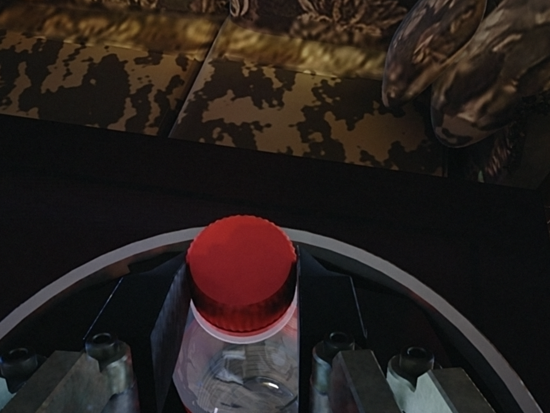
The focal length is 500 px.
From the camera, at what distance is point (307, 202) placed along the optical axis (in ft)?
1.713

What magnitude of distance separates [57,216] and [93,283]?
0.338 metres

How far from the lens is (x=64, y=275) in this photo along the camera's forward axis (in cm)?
19.9

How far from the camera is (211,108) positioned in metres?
1.189

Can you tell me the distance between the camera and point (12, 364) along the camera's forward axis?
0.080 metres

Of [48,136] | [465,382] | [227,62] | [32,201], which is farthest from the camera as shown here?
[227,62]

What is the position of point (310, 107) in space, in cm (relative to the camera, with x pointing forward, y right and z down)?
(119.4, 8.6, -23.6)

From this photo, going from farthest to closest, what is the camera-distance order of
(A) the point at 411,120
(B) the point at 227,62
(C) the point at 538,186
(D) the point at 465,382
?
(B) the point at 227,62, (A) the point at 411,120, (C) the point at 538,186, (D) the point at 465,382

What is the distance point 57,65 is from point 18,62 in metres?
0.101

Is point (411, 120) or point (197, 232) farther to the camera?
point (411, 120)

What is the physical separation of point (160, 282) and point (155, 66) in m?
1.254

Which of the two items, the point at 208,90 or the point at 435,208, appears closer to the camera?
the point at 435,208

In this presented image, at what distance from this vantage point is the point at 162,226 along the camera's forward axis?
0.502 meters

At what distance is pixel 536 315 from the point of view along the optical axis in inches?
17.67

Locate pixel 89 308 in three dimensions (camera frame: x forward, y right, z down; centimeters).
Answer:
(21.2, -7.9, 4.4)

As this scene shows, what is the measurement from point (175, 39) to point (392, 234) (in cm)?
104.7

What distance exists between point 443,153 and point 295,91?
384mm

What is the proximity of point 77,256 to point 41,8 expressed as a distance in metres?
1.222

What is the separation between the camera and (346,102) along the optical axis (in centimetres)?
120.6

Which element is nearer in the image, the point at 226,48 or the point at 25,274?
the point at 25,274

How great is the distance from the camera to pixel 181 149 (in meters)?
0.565

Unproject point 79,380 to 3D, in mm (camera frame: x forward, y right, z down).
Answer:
(74, -29, 26)

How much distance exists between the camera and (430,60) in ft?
3.267
